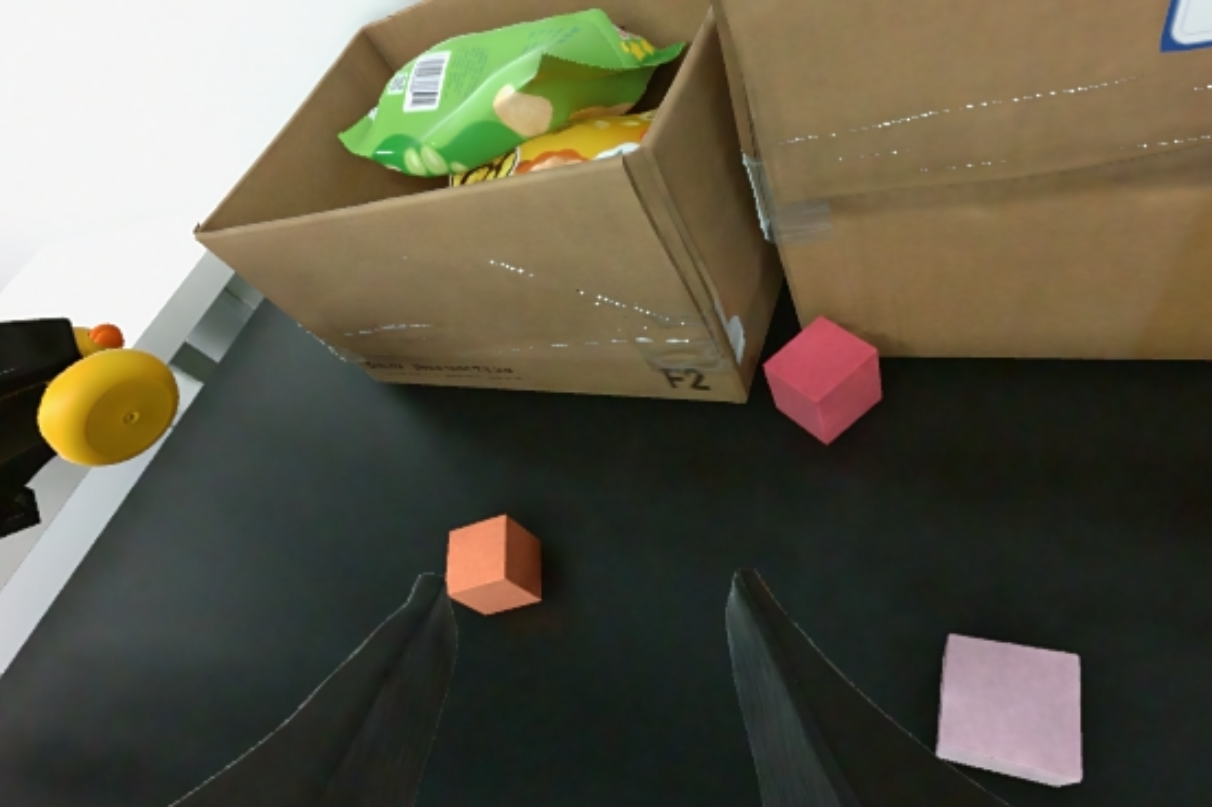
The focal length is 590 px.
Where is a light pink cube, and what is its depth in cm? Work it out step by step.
Position in the image: (982, 718)
Edge pixels: (1003, 773), (1024, 647)
Apparent size = √((1024 − 1003)² + (773 − 647)²) = 128 px
True size ≈ 4.0 cm
Distance = focal length × true size / apparent size = 590 × 4.0 / 128 = 18.4 cm
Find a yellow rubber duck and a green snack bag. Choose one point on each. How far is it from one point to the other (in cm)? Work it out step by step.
Yellow rubber duck: at (86, 422), depth ≈ 21.6 cm
Green snack bag: at (540, 82), depth ≈ 28.7 cm
Difference across the image ≈ 23.2 cm
Depth difference = 28.7 − 21.6 = 7.1 cm
Distance = √(difference across the image² + depth difference²) = √(23.2² + 7.1²) = 24.3 cm
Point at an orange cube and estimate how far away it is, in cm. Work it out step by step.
Position in the image: (498, 573)
Edge pixels: (447, 564), (541, 564)
Apparent size = 541 − 447 = 94 px
True size ≈ 4.8 cm
Distance = focal length × true size / apparent size = 590 × 4.8 / 94 = 30.1 cm
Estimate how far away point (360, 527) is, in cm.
39.1
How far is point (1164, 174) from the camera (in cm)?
17.2
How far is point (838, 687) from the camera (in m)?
0.097
